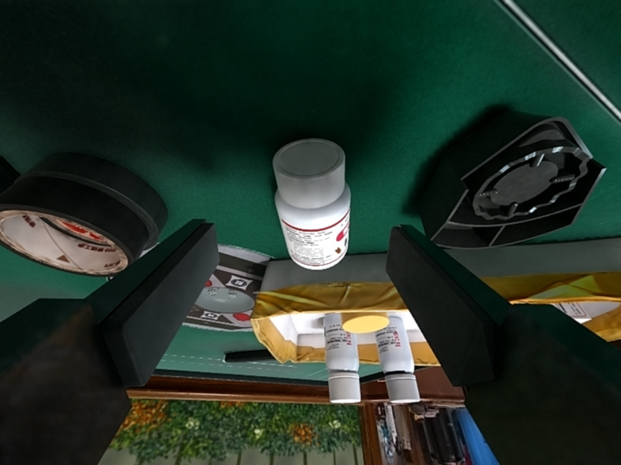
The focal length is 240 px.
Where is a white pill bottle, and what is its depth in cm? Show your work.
Location: (323, 236)
Edge pixels: (283, 230), (349, 223)
Size in the image = sqrt((349 - 283)**2 + (230 - 223)**2) = 66 px
Real size ~ 3.3 cm
Distance = focal length * real size / size in the image = 240 * 3.3 / 66 = 12.0 cm
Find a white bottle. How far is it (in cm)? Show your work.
Location: (340, 357)
Edge pixels: (324, 343), (356, 342)
Size in the image = sqrt((356 - 324)**2 + (343 - 342)**2) = 32 px
Real size ~ 3.4 cm
Distance = focal length * real size / size in the image = 240 * 3.4 / 32 = 25.5 cm
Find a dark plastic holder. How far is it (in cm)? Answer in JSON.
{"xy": [528, 182], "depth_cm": 9.9}
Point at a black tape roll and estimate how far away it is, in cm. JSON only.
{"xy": [128, 239], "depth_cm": 11.9}
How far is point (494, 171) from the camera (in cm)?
9.3
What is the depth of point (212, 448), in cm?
99.4
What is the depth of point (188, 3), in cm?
7.6
